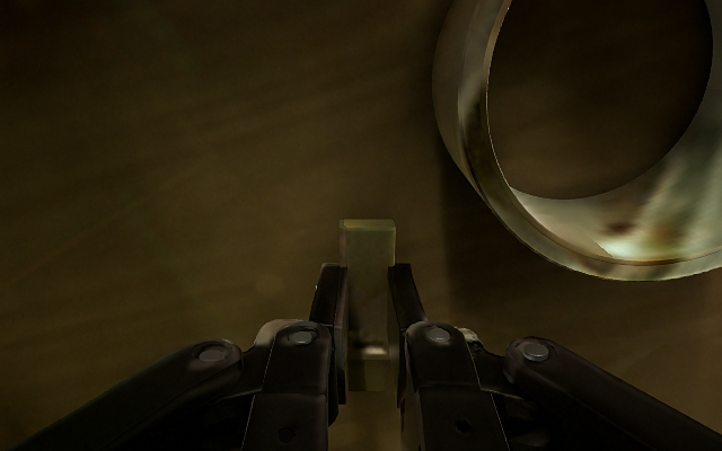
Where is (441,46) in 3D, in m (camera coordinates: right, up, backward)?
(0.022, 0.049, -0.130)

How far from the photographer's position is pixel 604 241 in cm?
12.0

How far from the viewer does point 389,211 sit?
0.160m

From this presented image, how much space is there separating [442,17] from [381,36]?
19 mm

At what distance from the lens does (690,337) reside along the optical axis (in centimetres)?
17.3

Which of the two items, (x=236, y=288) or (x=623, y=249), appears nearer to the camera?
(x=623, y=249)

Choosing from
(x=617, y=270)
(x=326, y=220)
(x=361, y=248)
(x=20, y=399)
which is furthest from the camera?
(x=20, y=399)

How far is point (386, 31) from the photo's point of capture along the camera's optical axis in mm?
142

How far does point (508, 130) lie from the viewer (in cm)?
15.0

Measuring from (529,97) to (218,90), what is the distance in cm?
9.6

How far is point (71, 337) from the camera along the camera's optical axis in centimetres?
18.0

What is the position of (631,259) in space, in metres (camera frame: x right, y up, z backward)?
(0.062, -0.008, -0.110)

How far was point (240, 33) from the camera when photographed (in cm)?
14.3

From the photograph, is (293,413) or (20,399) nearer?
(293,413)

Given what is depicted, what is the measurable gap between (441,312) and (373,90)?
0.266 feet

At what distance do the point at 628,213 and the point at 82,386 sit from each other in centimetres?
20.4

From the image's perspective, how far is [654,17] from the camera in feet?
0.454
